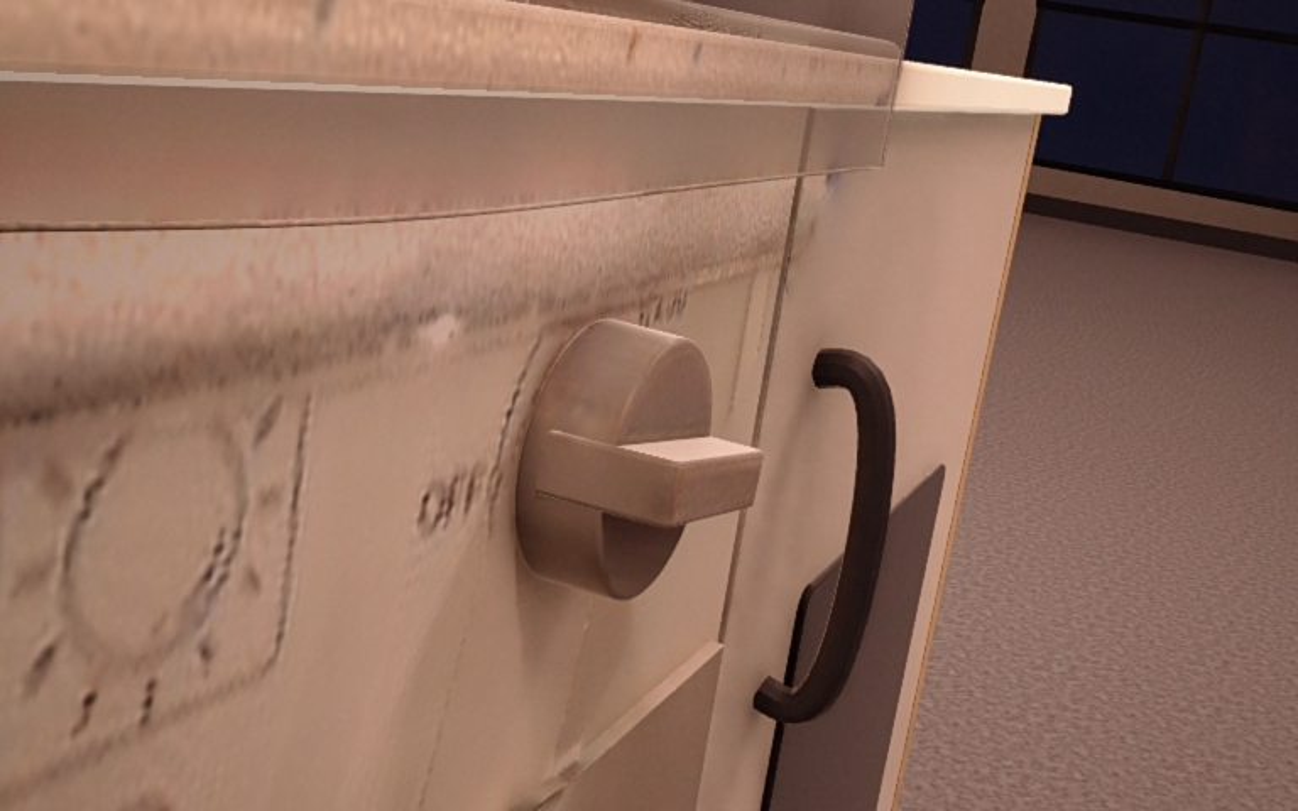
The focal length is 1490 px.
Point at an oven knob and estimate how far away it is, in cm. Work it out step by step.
Position in the image: (583, 504)
Edges: (606, 596), (674, 334)
Size in pixels = √((674 - 606)² + (596 - 334)²) = 271 px
True size ≈ 3.8 cm
Distance = focal length · true size / size in pixels = 1490 · 3.8 / 271 = 20.9 cm
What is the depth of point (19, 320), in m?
0.117
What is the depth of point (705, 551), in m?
0.294
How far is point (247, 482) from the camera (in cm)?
15.0
